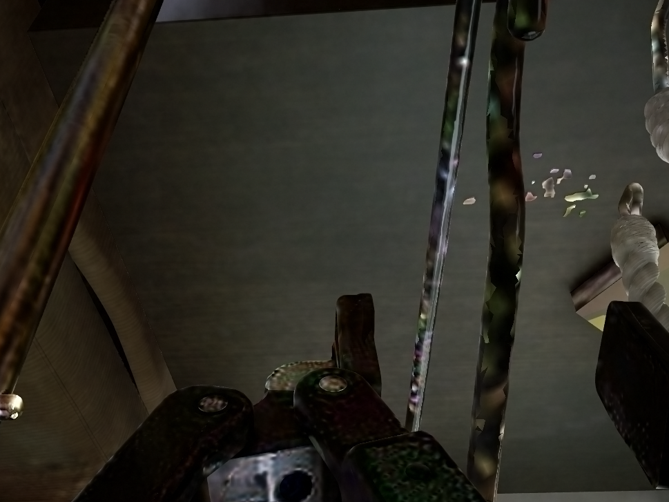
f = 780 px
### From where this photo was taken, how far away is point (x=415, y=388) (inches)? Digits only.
13.4

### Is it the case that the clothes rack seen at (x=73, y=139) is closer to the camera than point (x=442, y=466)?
No

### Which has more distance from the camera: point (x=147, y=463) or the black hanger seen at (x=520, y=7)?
black hanger seen at (x=520, y=7)

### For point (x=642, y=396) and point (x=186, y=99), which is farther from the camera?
point (x=186, y=99)

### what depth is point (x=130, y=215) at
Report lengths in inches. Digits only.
21.7

